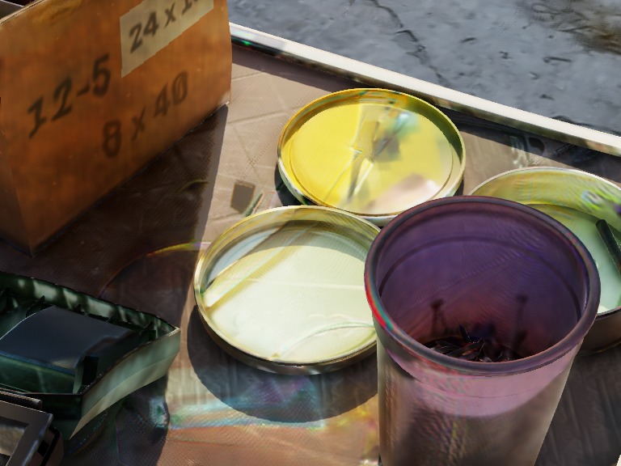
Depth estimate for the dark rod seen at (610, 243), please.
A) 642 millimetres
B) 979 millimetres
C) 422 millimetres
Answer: B
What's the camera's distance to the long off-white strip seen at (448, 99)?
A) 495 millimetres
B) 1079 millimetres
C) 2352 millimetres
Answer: B
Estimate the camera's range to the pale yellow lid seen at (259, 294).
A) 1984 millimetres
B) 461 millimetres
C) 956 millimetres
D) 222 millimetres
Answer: C
